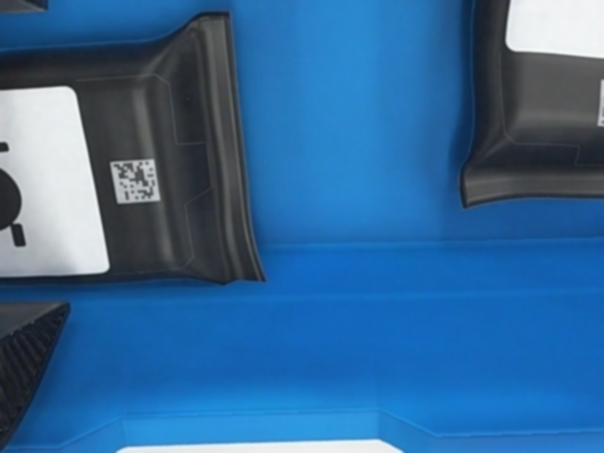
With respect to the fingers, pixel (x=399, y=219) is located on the right.
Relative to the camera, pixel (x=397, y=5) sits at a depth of nineteen centimetres.
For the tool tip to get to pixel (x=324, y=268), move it eight centimetres to the right, three centimetres down and two centimetres forward.
